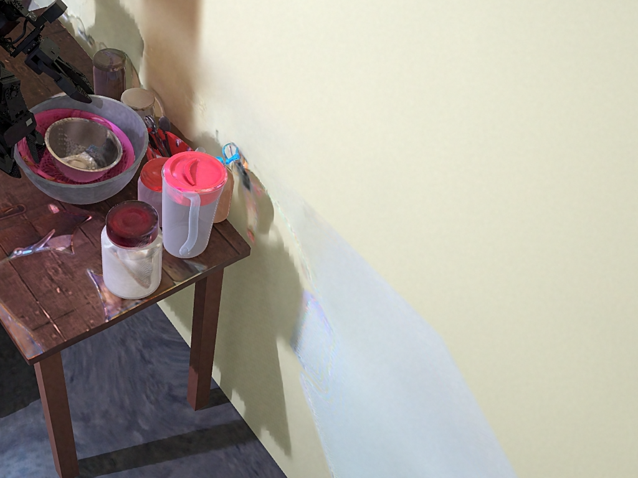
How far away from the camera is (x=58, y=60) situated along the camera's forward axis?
179.1 centimetres

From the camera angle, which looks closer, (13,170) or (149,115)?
(13,170)

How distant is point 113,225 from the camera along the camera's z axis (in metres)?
1.511

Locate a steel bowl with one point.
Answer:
[82,150]

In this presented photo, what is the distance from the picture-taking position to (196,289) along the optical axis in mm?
1944

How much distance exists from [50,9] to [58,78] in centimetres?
16.1

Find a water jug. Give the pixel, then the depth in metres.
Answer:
[182,220], 1.626 metres

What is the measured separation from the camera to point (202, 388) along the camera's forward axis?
2271mm

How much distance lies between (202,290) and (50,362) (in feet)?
1.333

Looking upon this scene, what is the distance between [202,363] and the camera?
2157 mm

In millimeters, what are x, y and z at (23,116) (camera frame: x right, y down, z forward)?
(-581, -241, 1480)

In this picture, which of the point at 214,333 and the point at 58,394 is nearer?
the point at 58,394

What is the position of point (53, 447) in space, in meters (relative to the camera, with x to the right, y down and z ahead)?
(-0.707, 0.557, 2.005)

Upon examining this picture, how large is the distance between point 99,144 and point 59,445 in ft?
2.615

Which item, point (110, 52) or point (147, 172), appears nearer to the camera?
point (147, 172)

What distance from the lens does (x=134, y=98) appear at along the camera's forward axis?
75.67 inches

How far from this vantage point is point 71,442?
78.82 inches

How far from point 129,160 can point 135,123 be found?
0.317 ft

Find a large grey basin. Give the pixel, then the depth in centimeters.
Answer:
[114,110], 185.5 centimeters

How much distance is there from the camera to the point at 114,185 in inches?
66.93

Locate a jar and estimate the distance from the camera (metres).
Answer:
(121, 271), 1.558 metres
